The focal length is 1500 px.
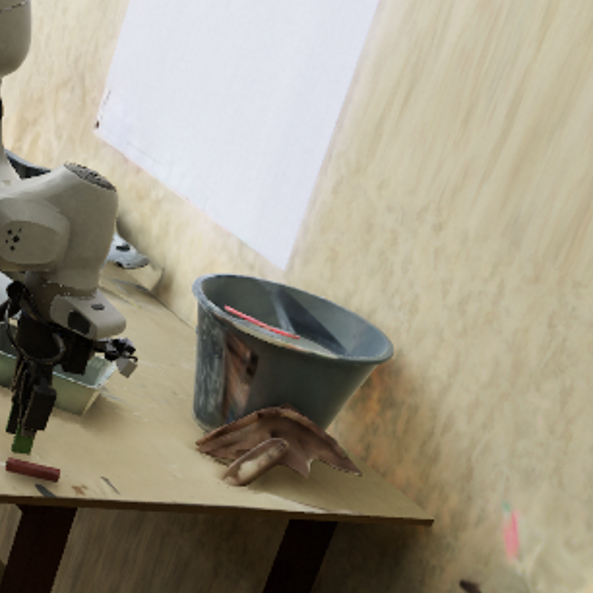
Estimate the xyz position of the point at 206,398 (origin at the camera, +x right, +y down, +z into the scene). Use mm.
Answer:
(-128, 144, 2130)

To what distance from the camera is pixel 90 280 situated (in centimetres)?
175.7

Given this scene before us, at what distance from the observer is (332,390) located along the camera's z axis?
208.7 centimetres

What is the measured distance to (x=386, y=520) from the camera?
2.09 meters

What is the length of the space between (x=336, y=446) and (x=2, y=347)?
509 mm

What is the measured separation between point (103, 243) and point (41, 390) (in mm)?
189

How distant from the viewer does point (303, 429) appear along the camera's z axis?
6.786 ft

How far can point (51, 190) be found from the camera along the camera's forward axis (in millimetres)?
1703

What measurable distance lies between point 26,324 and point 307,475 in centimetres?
48.0

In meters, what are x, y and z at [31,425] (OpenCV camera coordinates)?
(-0.316, 0.154, 1.775)

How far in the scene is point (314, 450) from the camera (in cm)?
205.9

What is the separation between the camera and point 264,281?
2286 millimetres

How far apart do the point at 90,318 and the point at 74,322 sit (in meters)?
0.02

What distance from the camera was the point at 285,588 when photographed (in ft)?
7.34

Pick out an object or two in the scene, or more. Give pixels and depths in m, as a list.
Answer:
- brown rag [291,433]: 2.071 m
- gray bucket [297,351]: 2.019 m
